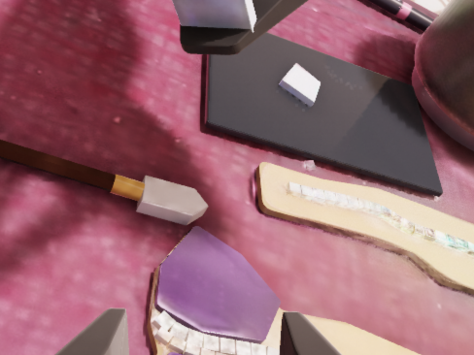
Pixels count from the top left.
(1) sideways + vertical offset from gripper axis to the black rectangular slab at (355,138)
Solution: The sideways and vertical offset from the gripper's axis to the black rectangular slab at (355,138) is 65 mm right and 66 mm down.
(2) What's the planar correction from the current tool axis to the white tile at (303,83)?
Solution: The sideways and vertical offset from the gripper's axis to the white tile at (303,83) is 41 mm right and 44 mm down.
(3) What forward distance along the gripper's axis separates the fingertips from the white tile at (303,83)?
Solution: The white tile at (303,83): 243 mm.
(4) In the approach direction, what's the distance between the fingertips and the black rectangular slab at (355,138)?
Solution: 227 mm along the approach axis.
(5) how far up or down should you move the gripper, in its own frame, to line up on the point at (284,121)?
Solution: The up/down offset of the point at (284,121) from the tool axis, in the gripper frame, is 53 mm down.
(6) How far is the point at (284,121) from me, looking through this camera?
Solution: It's about 334 mm away.
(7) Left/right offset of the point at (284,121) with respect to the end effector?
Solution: Estimate: 30 mm right.
